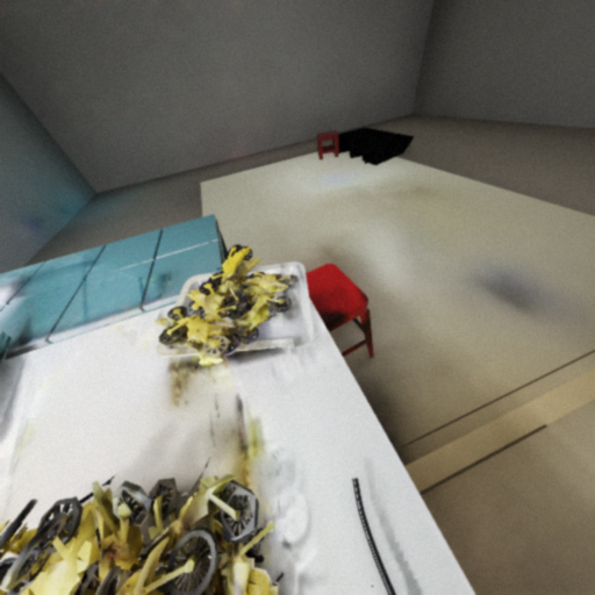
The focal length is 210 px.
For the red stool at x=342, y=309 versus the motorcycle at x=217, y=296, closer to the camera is the motorcycle.
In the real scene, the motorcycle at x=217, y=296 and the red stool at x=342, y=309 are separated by 20.5in, point to point.
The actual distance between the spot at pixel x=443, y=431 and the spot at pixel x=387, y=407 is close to 8.4in.
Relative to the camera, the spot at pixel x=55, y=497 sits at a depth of 10.5in.
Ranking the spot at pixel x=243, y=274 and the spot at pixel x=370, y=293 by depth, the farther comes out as the spot at pixel x=370, y=293.
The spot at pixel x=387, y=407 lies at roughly 36.9in from the camera.
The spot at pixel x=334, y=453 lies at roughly 10.2in from the camera.
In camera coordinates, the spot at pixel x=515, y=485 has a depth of 28.4in.
